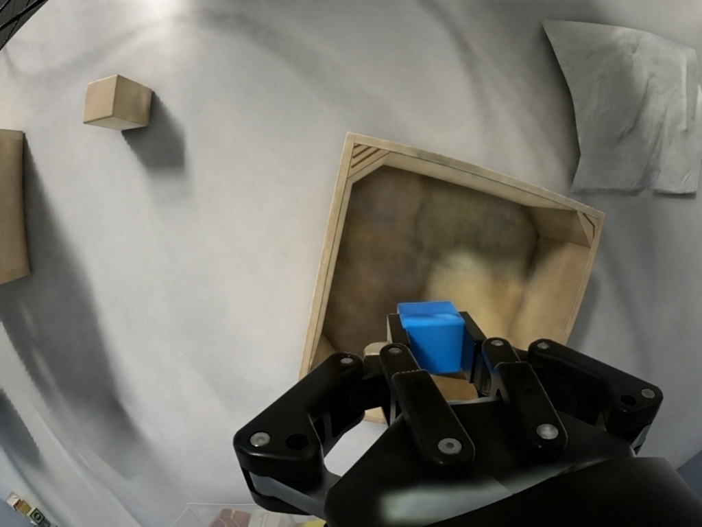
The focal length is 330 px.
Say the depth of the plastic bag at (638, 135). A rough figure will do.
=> 0.17 m.
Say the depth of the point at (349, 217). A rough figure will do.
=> 0.19 m.
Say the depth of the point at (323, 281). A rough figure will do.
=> 0.14 m.
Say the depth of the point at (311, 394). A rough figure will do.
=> 0.10 m.
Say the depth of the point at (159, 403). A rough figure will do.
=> 0.23 m.
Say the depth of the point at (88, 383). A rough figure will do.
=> 0.24 m.
